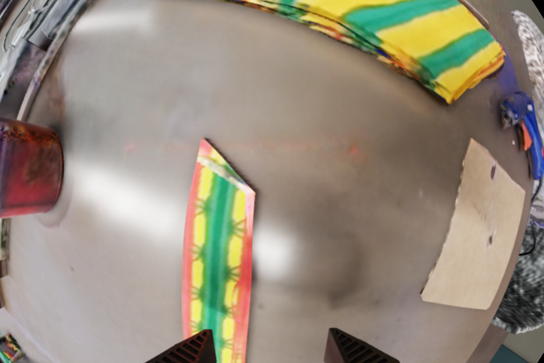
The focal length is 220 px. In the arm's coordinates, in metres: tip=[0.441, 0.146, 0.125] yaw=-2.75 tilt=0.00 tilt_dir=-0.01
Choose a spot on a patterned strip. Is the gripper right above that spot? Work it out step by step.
Patterned strip: at (219, 185)
Where the gripper would land: (269, 308)
Error right in the picture: about -0.034 m
Error up in the picture: about 0.092 m
Picture right, in the arm's axes = (cos(yaw), sin(yaw)) = (cos(-2.75), sin(-2.75)) = (-0.924, -0.382)
Picture up, in the arm's axes = (-sin(yaw), cos(yaw)) = (0.382, -0.924)
Move = error right * picture right + error up * picture up = -0.034 * (-0.924, -0.382) + 0.092 * (0.382, -0.924) = (0.067, -0.072) m
Target = tip + move = (0.441, 0.146) + (0.067, -0.072) = (0.508, 0.074) m
Length of the move = sqrt(0.067^2 + (-0.072)^2) = 0.098 m
Lined up (within 0.02 m)? 0.098 >= 0.02, so no
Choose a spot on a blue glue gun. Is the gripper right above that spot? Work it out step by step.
Blue glue gun: at (508, 121)
Where the gripper would land: (269, 308)
Error right in the picture: about 0.260 m
Error up in the picture: about 0.163 m
Picture right, in the arm's axes = (cos(yaw), sin(yaw)) = (cos(-2.75), sin(-2.75)) = (-0.924, -0.382)
Picture up, in the arm's axes = (-sin(yaw), cos(yaw)) = (0.382, -0.924)
Move = error right * picture right + error up * picture up = 0.260 * (-0.924, -0.382) + 0.163 * (0.382, -0.924) = (-0.178, -0.250) m
Target = tip + move = (0.441, 0.146) + (-0.178, -0.250) = (0.263, -0.104) m
Length of the move = sqrt((-0.178)^2 + (-0.250)^2) = 0.307 m
Lined up (within 0.02 m)? 0.307 >= 0.02, so no
